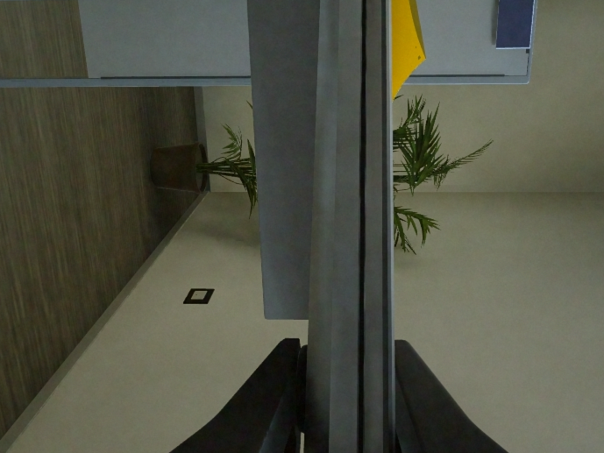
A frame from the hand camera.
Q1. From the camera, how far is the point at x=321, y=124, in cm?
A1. Roughly 10.1 centimeters.

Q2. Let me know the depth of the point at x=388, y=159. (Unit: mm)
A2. It's roughly 92 millimeters from the lens.

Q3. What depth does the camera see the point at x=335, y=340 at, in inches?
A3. Around 3.2 inches.

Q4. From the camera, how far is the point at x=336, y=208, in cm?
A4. Maybe 8.9 centimeters.

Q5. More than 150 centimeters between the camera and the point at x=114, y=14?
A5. no

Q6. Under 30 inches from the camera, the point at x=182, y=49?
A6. no

